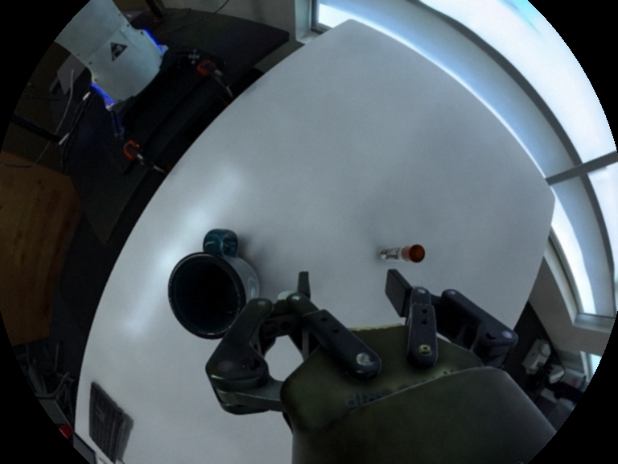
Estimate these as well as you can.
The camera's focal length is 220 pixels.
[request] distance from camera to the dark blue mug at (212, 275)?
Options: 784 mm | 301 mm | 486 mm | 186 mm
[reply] 301 mm
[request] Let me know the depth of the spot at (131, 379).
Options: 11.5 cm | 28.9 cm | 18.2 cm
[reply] 28.9 cm
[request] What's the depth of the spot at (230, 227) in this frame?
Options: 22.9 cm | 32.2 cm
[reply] 32.2 cm
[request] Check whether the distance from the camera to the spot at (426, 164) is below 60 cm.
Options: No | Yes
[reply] Yes
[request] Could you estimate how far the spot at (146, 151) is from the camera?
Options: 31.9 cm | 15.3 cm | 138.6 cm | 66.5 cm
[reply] 31.9 cm
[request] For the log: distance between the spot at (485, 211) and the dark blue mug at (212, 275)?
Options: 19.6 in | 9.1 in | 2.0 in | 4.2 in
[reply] 19.6 in
